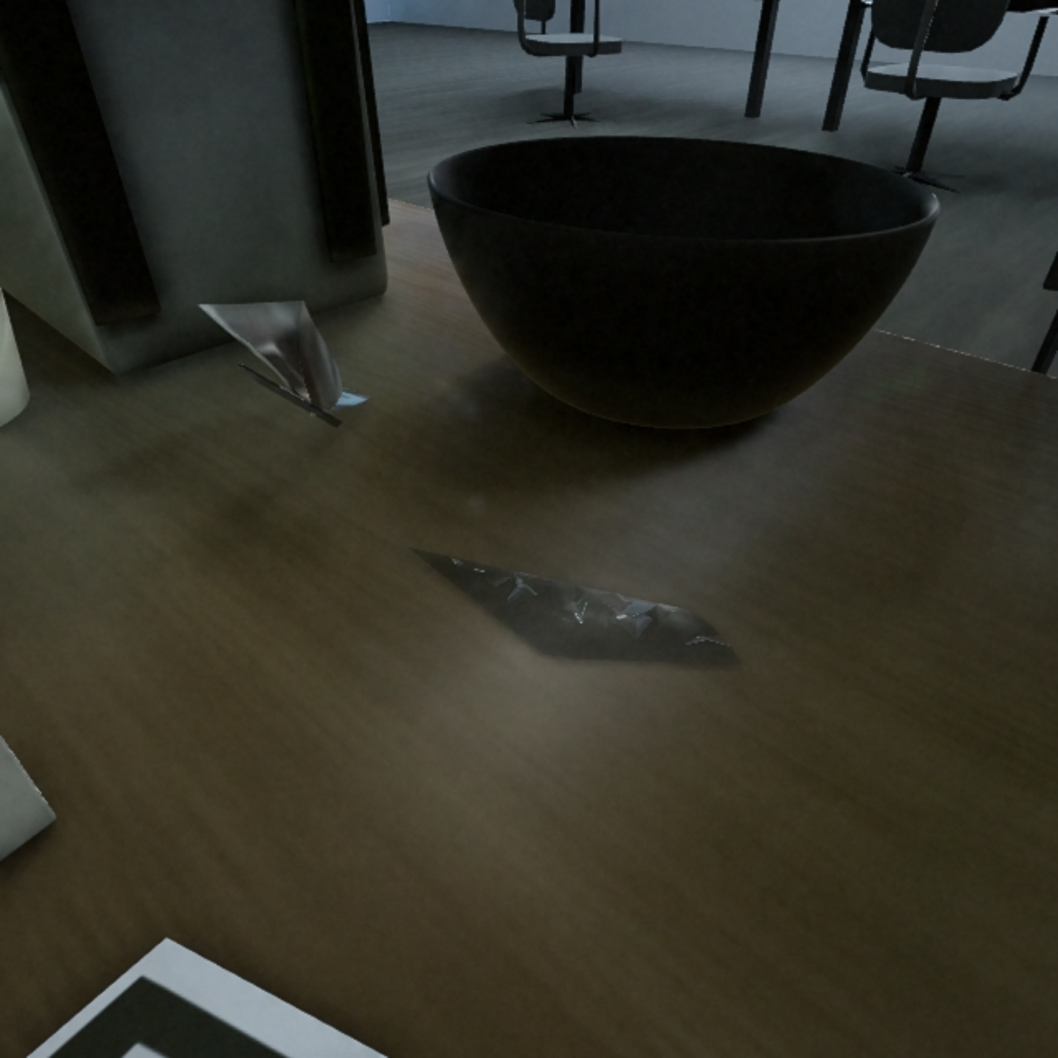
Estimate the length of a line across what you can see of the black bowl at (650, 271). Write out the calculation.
Real size: about 13.2 cm
Edge pixels: (456, 273), (899, 292)
Size in the image = sqrt((899 - 456)^2 + (292 - 273)^2) = 443 px
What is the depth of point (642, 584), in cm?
19.8
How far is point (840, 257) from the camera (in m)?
0.20
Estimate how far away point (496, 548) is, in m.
0.21
